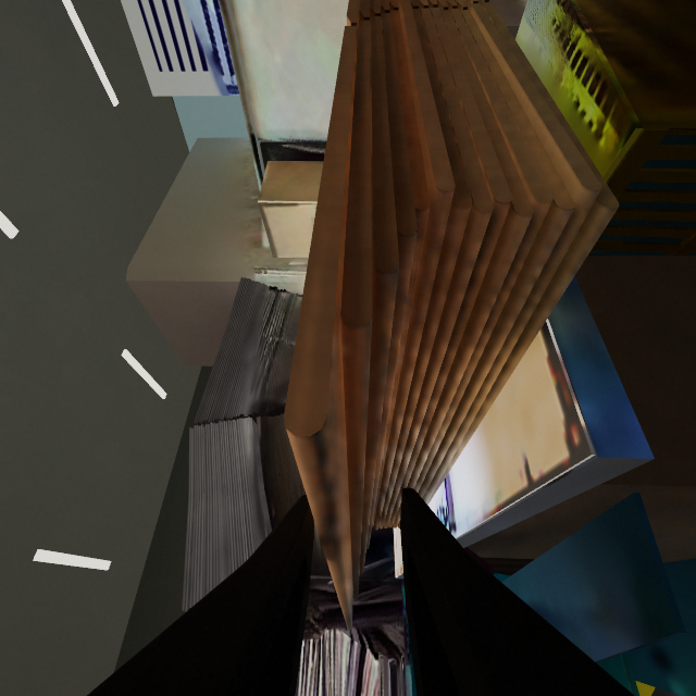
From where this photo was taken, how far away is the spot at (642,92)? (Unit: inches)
13.1 inches
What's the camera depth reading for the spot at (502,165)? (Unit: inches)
4.8 inches
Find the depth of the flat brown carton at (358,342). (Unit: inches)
2.5 inches
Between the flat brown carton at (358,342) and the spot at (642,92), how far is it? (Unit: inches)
17.1 inches
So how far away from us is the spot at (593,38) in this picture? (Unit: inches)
14.8 inches
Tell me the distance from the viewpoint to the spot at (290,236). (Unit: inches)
43.0 inches
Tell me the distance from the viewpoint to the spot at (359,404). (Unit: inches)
3.1 inches
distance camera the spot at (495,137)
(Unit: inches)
5.2 inches
